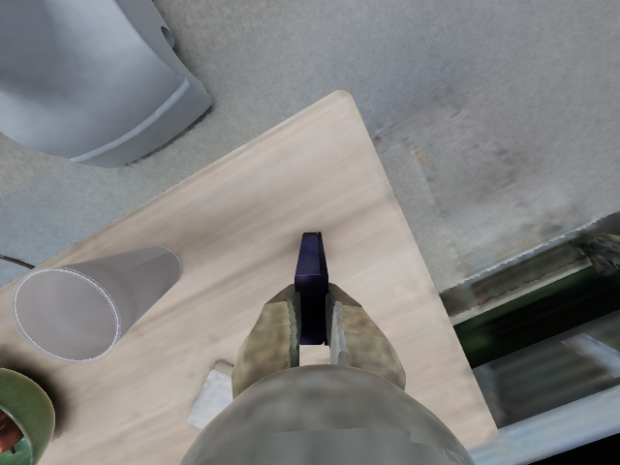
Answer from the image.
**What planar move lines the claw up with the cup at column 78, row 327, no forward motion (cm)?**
That's 24.1 cm to the left and 5.8 cm down.

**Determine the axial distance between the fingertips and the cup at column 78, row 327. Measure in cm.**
2.5 cm.

